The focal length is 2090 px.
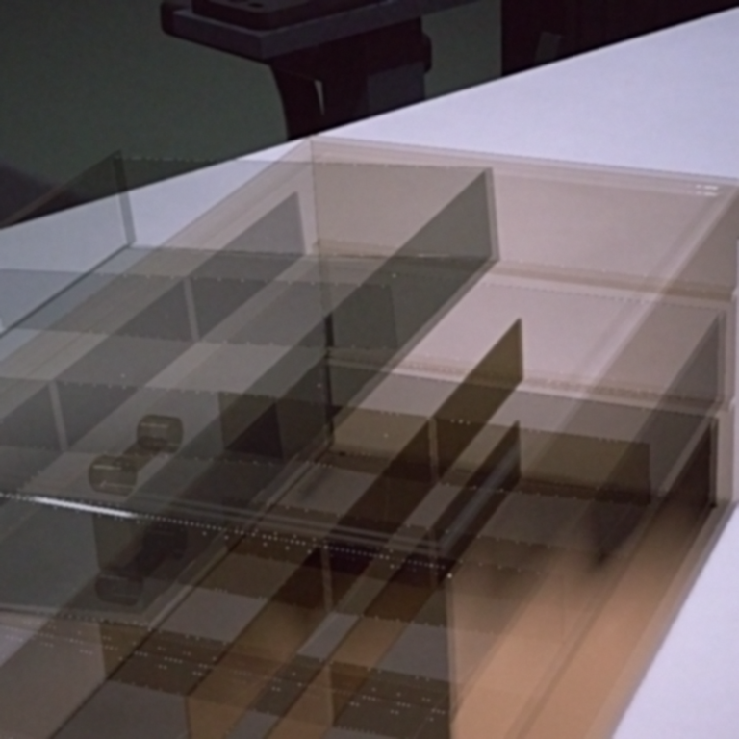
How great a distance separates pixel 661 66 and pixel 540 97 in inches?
2.97

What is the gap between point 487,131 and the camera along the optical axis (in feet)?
3.149

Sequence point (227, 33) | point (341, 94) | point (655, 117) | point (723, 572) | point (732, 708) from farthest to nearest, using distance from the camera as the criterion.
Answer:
point (341, 94), point (227, 33), point (655, 117), point (723, 572), point (732, 708)

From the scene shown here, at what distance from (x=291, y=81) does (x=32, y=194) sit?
0.205m

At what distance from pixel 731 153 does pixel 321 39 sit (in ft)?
0.920

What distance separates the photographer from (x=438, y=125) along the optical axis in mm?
972

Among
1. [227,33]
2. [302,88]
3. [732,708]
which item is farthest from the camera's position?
[302,88]

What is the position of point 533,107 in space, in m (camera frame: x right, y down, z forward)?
(0.078, -0.124, 0.990)

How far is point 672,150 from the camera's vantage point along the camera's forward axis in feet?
3.018

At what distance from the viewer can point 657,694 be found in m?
0.529

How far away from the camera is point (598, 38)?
2.259 metres

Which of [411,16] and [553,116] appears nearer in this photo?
[553,116]

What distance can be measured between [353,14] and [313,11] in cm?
2.4

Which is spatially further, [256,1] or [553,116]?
[256,1]

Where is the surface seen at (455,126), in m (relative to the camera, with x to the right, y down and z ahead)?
(0.040, -0.112, 0.969)

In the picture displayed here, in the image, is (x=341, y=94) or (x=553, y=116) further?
(x=341, y=94)

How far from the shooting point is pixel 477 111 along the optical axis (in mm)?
989

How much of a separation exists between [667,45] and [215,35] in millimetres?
238

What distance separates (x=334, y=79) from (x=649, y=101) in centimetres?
25.2

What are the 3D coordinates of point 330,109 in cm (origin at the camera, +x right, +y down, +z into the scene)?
(-2.2, -14.9, 119.6)

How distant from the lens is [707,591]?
22.58 inches

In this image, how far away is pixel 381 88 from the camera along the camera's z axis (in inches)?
46.06

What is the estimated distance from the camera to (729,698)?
20.68 inches
